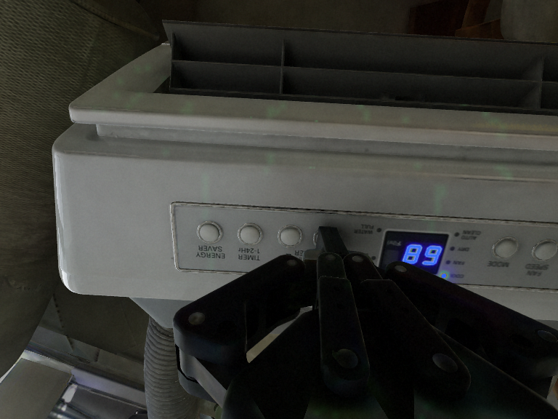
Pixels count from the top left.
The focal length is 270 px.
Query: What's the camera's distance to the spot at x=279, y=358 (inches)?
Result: approximately 2.9 inches
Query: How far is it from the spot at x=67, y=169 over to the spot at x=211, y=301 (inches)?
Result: approximately 5.3 inches
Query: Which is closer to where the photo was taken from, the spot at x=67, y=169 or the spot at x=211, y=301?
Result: the spot at x=211, y=301
